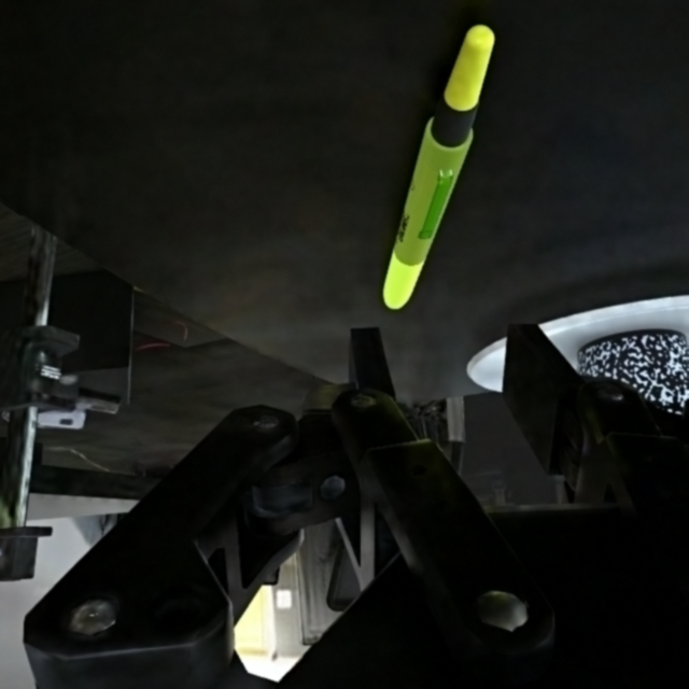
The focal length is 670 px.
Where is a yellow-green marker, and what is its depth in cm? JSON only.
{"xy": [415, 238], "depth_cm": 22.3}
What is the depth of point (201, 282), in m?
0.281
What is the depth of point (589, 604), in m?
0.083
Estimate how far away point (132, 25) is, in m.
0.144
